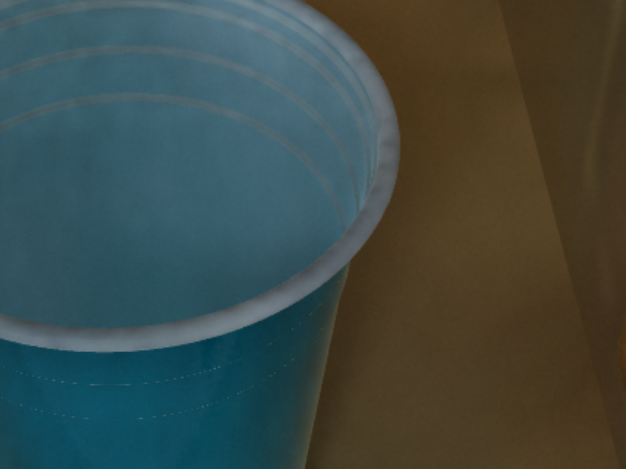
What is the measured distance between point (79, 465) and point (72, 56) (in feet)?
0.268

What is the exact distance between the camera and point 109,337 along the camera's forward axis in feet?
0.906

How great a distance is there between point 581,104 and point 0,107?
14.6 cm

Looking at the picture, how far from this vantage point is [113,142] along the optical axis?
14.30 inches

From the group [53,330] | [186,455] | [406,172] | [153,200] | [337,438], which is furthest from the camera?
[406,172]

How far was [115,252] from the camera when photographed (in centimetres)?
38.2

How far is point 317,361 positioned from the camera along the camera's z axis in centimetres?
32.6

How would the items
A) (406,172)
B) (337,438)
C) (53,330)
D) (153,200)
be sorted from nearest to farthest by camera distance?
(53,330) < (153,200) < (337,438) < (406,172)

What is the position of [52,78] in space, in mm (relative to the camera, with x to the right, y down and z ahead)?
(-50, -30, 350)

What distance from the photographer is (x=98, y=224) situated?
1.233 ft

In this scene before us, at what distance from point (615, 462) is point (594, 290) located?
0.041 m

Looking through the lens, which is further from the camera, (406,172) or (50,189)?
(406,172)

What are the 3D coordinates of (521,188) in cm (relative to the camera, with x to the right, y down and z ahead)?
(5.3, -1.2, 46.9)

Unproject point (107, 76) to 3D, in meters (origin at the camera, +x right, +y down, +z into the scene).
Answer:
(-0.040, -0.030, 0.353)

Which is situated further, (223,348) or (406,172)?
(406,172)

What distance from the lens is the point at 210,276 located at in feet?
1.257

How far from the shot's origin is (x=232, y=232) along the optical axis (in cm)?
37.2

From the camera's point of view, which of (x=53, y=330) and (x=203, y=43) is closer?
(x=53, y=330)

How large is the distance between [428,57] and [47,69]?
177 mm

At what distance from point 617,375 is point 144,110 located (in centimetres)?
12.4

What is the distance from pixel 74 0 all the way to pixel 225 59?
0.030 m

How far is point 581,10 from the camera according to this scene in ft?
1.390

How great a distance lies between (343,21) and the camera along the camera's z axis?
0.514m
